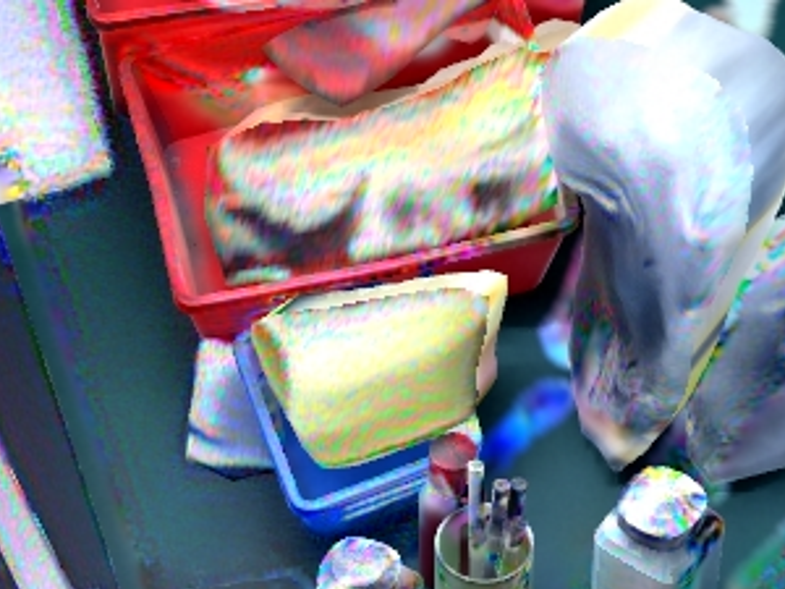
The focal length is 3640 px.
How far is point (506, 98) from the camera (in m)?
2.65
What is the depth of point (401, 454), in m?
2.58
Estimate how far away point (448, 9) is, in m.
2.71
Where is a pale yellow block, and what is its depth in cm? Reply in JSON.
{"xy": [435, 357], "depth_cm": 250.8}
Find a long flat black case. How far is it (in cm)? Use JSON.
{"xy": [1, 383], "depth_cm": 261.3}
